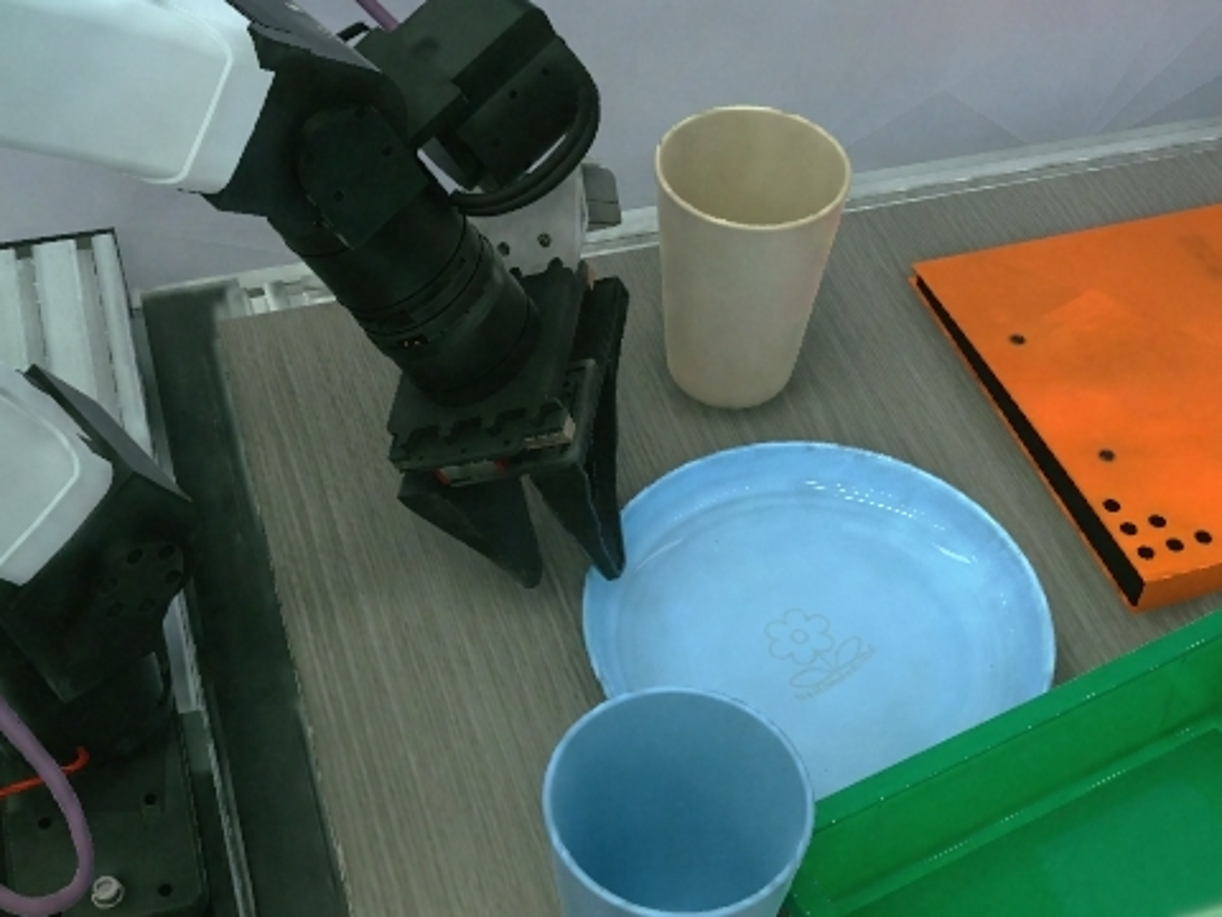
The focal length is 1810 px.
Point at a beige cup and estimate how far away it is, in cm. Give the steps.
Position in the image: (749, 317)
Edge pixels: (753, 106), (753, 405)
Size in pixels = 405 - 106 = 299 px
Real size ~ 14.1 cm
Depth = focal length * real size / size in pixels = 1810 * 14.1 / 299 = 85.4 cm
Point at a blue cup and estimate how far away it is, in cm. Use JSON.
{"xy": [637, 829], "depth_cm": 65.7}
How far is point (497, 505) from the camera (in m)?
0.755
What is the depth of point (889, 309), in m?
0.938
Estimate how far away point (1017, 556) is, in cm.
79.2
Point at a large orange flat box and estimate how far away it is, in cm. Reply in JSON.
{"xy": [1106, 368], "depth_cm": 89.3}
